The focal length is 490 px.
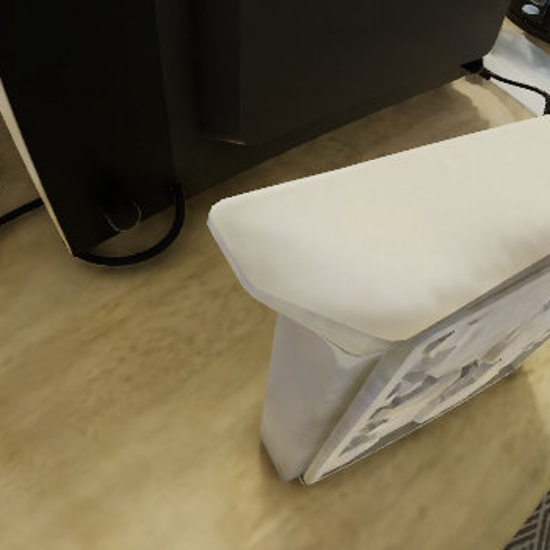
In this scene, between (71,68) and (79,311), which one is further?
(79,311)

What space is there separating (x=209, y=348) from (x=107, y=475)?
8.5cm

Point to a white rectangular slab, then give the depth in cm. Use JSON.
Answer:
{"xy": [375, 276], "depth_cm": 7.1}

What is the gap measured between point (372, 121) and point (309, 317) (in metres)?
0.332

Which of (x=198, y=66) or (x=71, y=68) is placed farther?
(x=198, y=66)

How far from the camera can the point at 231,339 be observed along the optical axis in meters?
0.256

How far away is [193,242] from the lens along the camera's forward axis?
291 mm

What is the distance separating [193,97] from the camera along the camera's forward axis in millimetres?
230

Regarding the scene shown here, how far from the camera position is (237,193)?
0.314 meters

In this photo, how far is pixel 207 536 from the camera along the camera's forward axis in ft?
0.653

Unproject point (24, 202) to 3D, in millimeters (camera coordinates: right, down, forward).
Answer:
(-173, -51, 303)

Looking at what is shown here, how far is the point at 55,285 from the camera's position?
10.57 inches

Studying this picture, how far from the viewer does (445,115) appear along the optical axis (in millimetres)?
380

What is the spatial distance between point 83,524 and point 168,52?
0.222 metres

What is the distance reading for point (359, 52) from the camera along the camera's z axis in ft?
0.789

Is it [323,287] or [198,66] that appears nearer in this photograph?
[323,287]

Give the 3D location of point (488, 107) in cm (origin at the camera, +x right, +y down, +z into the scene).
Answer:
(19.3, -15.4, 39.4)

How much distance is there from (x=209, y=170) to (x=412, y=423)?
0.590 feet
